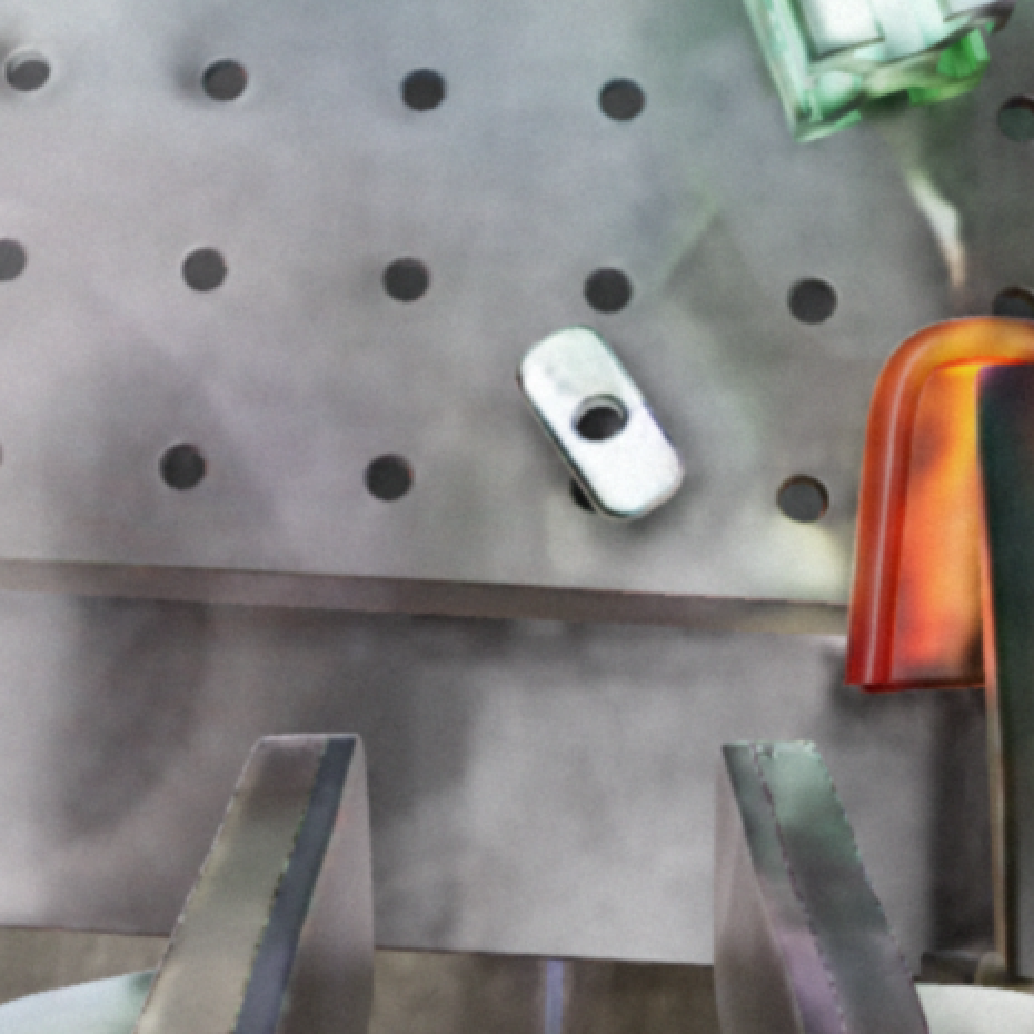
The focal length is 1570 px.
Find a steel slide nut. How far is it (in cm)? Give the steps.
Position in the image: (619, 461)
Endpoints: (543, 338), (655, 506)
Span in pixels = √((655 − 543)² + (506 − 338)²) = 202 px
Physical span ≈ 2.5 cm
Distance from the camera = focal length × physical span / span in pixels = 1570 × 2.5 / 202 = 19.4 cm
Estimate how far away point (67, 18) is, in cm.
20.4
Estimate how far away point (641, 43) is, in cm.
20.3
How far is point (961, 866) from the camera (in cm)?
19.9
